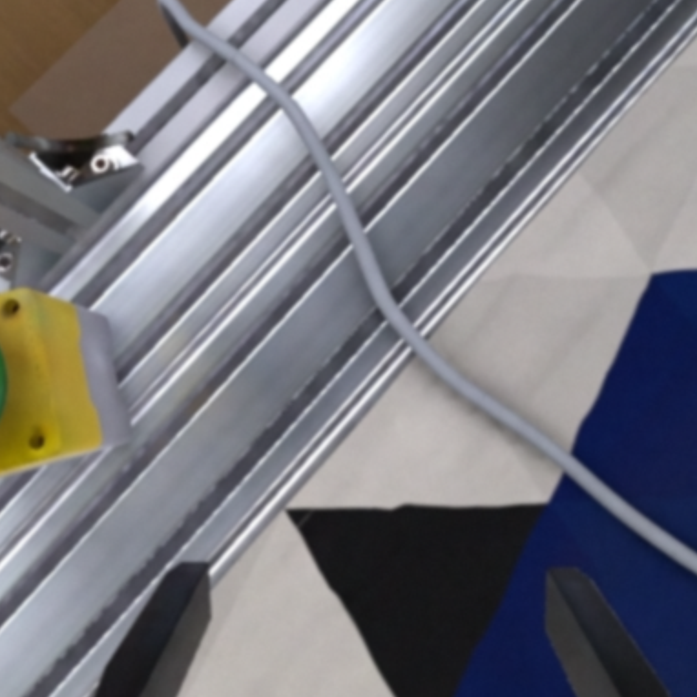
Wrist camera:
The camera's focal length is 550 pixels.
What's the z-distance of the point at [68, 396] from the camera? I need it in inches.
9.0 inches.
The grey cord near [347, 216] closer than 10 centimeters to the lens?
No.
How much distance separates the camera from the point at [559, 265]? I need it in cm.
27.7 centimeters.
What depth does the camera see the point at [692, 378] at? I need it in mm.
266 millimeters.
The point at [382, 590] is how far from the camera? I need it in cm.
26.9 centimeters.
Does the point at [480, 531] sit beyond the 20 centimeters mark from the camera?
Yes.
